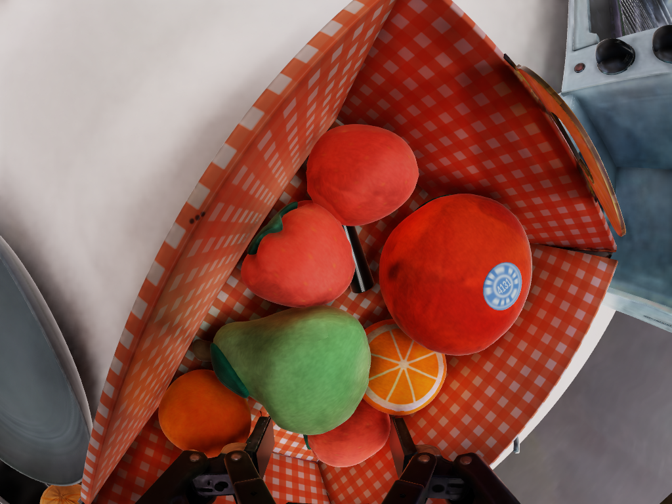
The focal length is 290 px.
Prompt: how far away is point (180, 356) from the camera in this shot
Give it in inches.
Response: 5.4 in

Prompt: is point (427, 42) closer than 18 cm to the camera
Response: Yes

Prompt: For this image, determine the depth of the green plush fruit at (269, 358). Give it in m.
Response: 0.111 m

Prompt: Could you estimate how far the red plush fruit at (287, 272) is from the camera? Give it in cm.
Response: 11.2 cm

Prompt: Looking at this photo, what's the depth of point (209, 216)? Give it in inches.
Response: 2.5 in

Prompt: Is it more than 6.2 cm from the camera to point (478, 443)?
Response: Yes

